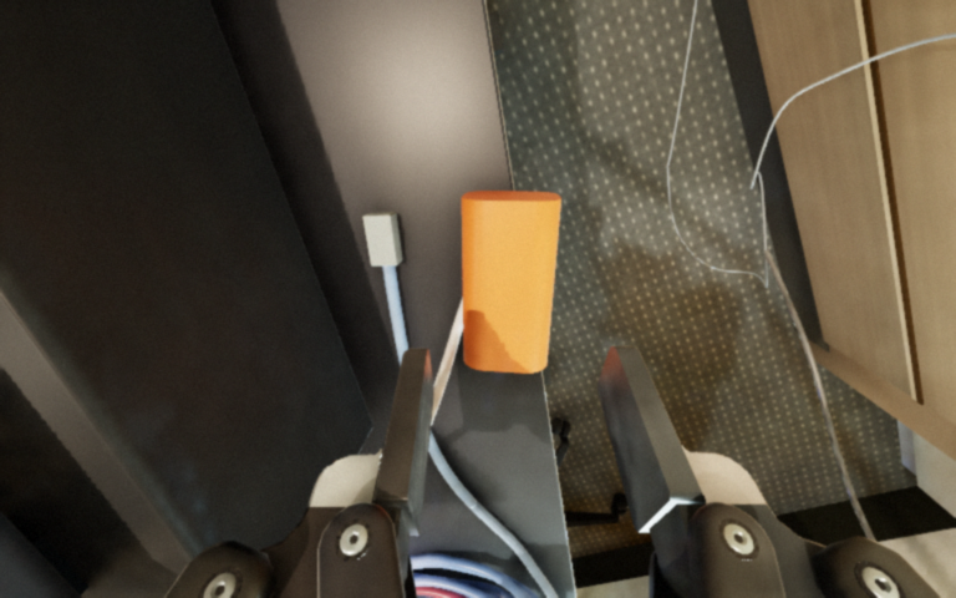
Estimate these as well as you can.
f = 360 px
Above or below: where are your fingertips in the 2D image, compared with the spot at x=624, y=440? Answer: above
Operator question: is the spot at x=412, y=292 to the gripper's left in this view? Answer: yes
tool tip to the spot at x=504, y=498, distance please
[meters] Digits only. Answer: 0.142
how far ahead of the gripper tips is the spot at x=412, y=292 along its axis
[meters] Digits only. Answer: 0.060
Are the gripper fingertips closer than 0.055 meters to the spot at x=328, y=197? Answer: no
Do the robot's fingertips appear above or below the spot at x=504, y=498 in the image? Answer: above
